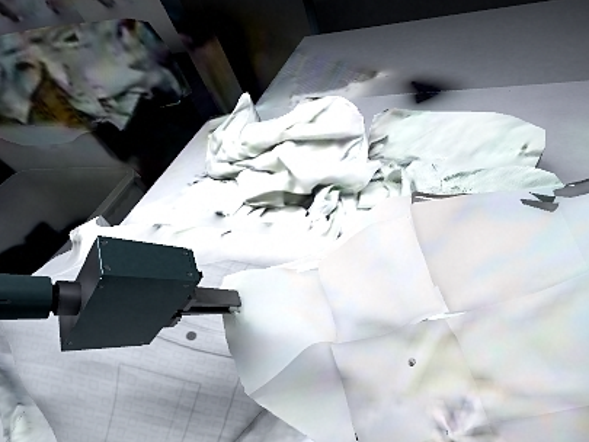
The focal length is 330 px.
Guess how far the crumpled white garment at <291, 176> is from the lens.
791 millimeters

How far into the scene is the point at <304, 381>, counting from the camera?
413 millimeters

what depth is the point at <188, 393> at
548 millimeters

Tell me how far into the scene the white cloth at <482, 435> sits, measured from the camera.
308 millimeters

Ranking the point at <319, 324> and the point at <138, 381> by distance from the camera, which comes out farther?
the point at <138, 381>

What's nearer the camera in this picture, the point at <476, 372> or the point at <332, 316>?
the point at <476, 372>

